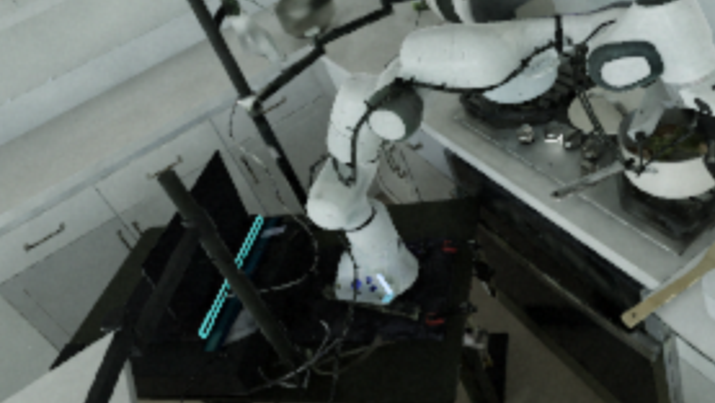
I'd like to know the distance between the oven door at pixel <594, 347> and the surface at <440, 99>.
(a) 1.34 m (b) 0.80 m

b

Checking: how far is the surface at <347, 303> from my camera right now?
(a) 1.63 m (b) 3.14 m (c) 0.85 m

a

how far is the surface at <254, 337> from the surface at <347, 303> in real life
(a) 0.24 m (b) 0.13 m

a

